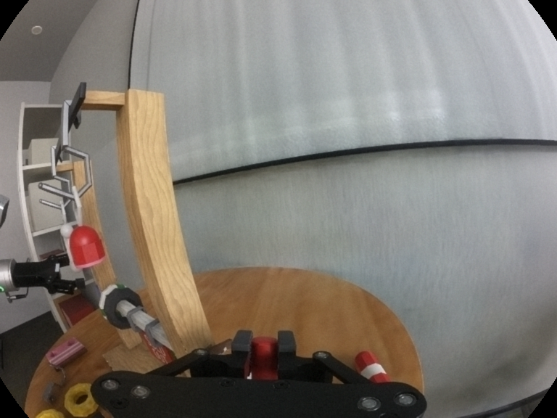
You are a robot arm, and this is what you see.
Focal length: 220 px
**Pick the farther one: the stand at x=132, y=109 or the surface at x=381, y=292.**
the surface at x=381, y=292

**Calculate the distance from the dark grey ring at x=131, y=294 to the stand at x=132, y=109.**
22.5 centimetres

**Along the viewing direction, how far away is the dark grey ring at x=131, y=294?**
22.1 centimetres

